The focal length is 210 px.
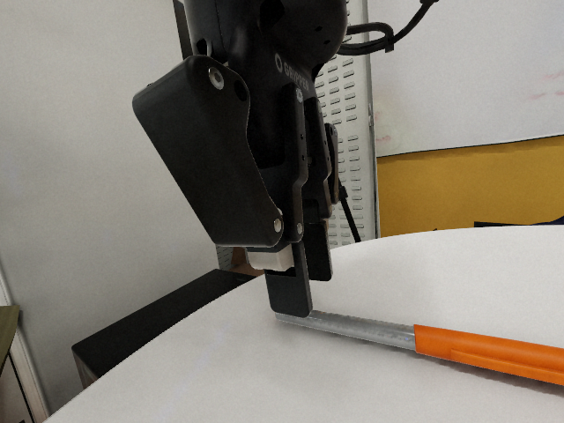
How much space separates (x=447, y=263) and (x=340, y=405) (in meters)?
0.16

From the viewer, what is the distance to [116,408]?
9.0cm

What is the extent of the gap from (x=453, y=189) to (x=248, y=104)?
4.559 feet

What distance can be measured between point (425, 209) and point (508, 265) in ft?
3.96

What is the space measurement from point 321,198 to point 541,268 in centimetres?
17.9

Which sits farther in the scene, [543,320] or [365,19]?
[365,19]

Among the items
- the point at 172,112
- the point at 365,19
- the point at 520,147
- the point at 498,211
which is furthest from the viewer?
the point at 498,211

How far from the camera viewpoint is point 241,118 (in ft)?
0.20

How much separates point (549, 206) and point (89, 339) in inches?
67.78

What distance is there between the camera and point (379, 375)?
3.73 inches

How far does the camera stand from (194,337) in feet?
0.42

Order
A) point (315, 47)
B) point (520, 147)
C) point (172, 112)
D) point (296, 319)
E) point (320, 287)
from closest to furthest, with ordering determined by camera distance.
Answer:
point (172, 112), point (315, 47), point (296, 319), point (320, 287), point (520, 147)

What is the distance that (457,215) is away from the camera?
1150 millimetres

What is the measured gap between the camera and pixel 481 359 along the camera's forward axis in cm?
8.8

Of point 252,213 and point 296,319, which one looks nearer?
point 252,213

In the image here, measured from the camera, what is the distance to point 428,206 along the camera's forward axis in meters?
1.21

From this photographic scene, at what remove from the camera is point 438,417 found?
0.08 metres

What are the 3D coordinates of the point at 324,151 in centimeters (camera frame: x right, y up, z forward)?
(2.2, 3.3, 11.7)

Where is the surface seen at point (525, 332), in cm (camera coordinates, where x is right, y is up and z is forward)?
(11.9, -5.9, 11.0)

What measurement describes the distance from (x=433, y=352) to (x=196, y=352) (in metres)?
0.12

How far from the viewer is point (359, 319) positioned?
0.377 feet

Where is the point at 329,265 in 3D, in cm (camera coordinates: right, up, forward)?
(2.8, -3.3, 13.3)

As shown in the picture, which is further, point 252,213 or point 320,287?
point 320,287
